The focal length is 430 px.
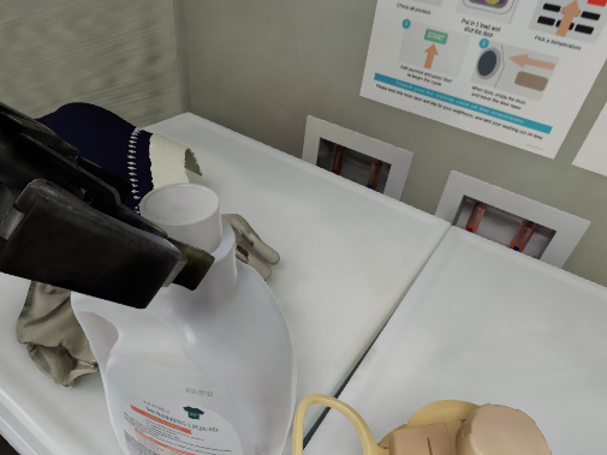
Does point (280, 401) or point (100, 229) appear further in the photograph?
point (280, 401)

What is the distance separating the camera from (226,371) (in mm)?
265

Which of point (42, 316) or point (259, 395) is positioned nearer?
point (259, 395)

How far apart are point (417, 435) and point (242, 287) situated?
0.144m

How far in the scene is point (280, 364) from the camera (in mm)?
305

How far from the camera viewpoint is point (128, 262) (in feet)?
0.506

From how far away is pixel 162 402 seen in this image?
295mm

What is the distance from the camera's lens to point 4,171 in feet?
0.480

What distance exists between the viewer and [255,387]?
279 mm

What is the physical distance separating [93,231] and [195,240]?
0.104 m

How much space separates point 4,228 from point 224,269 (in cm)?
14.2

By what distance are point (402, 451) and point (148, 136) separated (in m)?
0.548

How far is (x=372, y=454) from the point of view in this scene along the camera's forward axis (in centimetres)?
21.3

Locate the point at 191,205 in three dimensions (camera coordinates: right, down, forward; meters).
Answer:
(-0.066, -0.013, 0.256)

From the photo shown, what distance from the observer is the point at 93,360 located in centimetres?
46.2

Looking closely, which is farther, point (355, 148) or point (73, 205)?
point (355, 148)

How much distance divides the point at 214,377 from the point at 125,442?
0.586 feet

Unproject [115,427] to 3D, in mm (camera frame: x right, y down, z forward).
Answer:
(-166, 177, 374)

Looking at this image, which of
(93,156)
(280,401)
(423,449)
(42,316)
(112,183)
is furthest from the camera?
(93,156)

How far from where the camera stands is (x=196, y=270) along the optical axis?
0.218m

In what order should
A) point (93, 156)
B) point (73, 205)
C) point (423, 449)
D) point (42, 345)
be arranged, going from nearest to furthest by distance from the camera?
1. point (73, 205)
2. point (423, 449)
3. point (42, 345)
4. point (93, 156)

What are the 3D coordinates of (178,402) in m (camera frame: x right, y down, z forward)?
(-0.085, 0.120, 0.289)

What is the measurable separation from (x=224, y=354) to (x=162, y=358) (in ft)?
0.125
